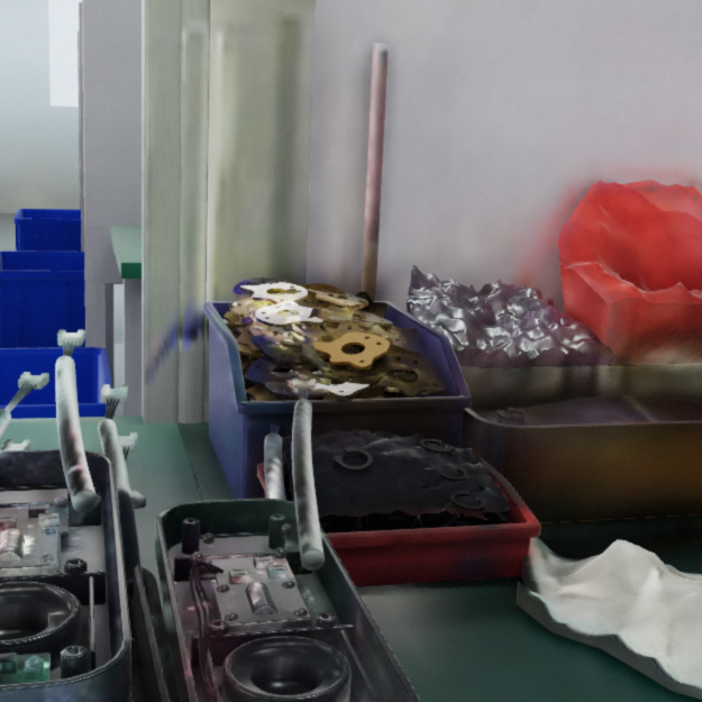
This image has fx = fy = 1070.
How far away from the viewer does the point at (x=652, y=371) sit? Write numbers in words. Answer: Eight hundred seven millimetres.
So how far away from us is the red tray near (x=504, y=555) in this picture? Write numbers in words. Answer: Five hundred sixty-two millimetres.
Estimate depth: the black open casing near (x=34, y=638). Write numbers in words. Answer: Three hundred sixteen millimetres.
Is the white crumpled cloth near (x=656, y=620) out past 200 millimetres from the camera? (Y/N) Answer: Y.
What's the camera depth reading for the point at (x=263, y=404)? Write numbers in words. Answer: Six hundred eight millimetres.
From this vantage point, how far off is the point at (x=371, y=621)? Write numbers in words. Answer: Three hundred eighty-nine millimetres.
which is nearer, the point at (x=285, y=411) or the point at (x=563, y=157) Answer: The point at (x=285, y=411).
